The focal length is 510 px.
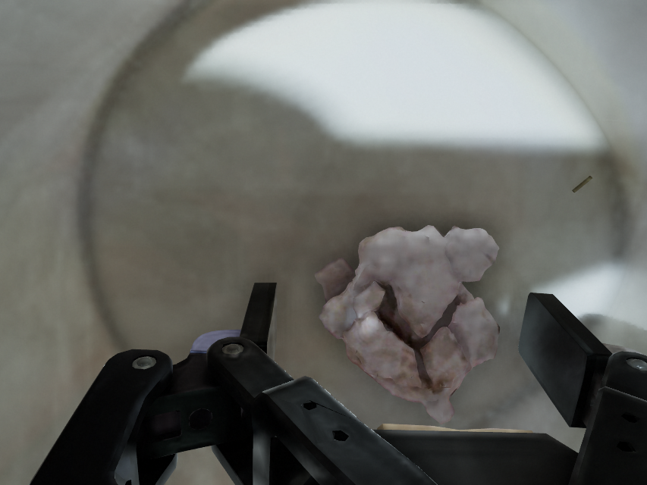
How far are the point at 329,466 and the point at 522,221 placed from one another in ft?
0.391

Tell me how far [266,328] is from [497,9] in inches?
4.18

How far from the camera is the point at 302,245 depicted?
169 millimetres

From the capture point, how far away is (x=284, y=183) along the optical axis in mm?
161

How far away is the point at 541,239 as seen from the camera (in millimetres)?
172

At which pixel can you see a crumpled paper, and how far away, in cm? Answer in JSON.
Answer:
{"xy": [426, 333], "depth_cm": 15.3}

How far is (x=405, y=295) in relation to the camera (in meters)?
0.149

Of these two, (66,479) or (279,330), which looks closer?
(66,479)

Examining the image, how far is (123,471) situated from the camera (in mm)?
84

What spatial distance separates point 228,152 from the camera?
156 mm

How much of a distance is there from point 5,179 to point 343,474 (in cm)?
10.0

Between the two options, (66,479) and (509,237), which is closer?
(66,479)

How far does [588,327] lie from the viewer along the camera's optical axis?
0.183m

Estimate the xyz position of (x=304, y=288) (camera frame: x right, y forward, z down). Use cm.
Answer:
(-0.7, 17.4, 1.6)

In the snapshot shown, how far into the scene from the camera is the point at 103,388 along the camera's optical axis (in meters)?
0.098

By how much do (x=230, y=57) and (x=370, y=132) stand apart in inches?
1.84

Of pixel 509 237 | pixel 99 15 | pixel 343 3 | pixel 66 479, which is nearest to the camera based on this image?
pixel 66 479

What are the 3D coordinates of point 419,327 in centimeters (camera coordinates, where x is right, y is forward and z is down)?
(2.8, 15.1, 2.5)
